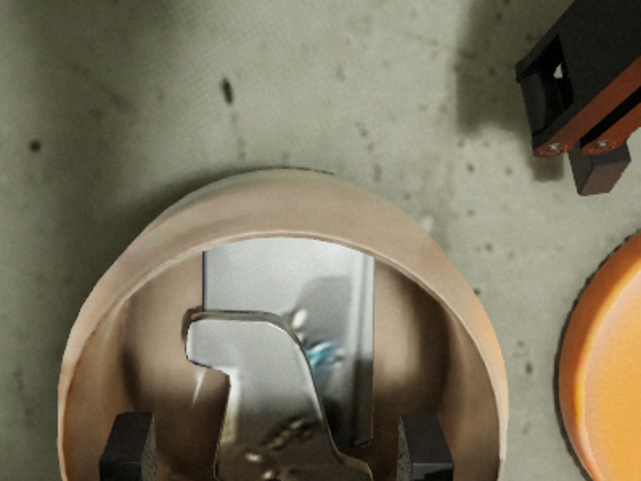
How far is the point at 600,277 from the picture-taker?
8.77 inches

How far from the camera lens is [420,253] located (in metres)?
0.18

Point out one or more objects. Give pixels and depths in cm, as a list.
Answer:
- silver metal plate (315, 364): 22.0 cm

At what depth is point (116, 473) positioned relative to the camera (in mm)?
162

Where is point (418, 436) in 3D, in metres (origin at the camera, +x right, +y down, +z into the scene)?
(0.018, 0.036, 0.171)

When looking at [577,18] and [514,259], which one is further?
[514,259]

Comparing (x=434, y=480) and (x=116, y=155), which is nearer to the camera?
(x=434, y=480)

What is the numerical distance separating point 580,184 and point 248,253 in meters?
0.08

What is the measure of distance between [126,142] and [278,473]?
87 millimetres

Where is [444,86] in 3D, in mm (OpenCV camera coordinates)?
(29, -36, 217)

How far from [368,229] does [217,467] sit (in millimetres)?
77

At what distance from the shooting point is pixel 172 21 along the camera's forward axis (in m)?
0.21

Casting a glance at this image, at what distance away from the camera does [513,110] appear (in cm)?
21.8

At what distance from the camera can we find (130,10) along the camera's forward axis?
0.21 meters

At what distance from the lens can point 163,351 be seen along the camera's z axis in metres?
0.22

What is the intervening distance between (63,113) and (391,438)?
0.369ft

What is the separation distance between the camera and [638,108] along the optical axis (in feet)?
0.52

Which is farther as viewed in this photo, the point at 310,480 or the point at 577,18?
the point at 310,480
